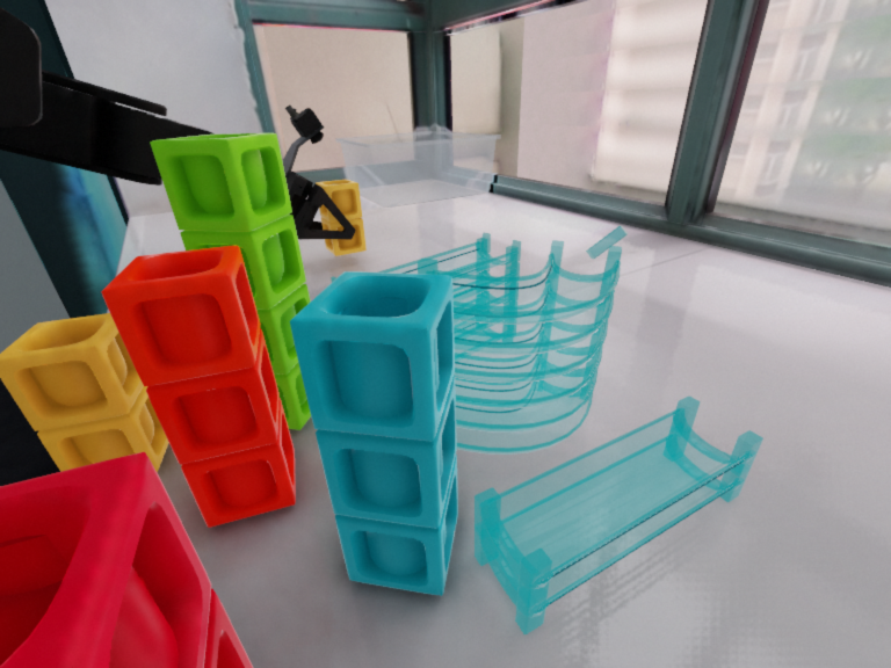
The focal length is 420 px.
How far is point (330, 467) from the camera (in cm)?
15.7
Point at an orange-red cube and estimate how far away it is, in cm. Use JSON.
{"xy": [232, 500], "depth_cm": 22.1}
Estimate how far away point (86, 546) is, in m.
0.063
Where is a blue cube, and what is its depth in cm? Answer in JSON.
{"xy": [370, 492], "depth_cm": 16.6}
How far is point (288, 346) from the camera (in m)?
0.271
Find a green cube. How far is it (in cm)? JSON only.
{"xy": [214, 197], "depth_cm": 21.8}
